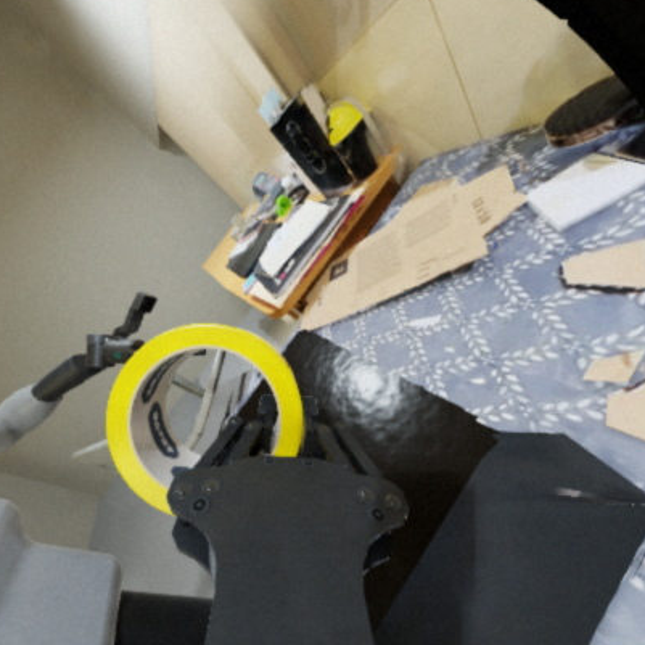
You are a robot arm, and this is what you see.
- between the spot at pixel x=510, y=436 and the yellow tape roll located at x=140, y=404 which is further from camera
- the spot at pixel x=510, y=436
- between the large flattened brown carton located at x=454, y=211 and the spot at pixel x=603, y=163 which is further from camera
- the large flattened brown carton located at x=454, y=211
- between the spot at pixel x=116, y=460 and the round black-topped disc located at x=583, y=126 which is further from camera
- the round black-topped disc located at x=583, y=126
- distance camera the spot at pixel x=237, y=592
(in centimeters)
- 7.0 centimeters
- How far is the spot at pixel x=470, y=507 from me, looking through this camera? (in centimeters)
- 19.2 centimeters
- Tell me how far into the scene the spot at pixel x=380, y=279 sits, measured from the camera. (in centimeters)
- 55.8 centimeters
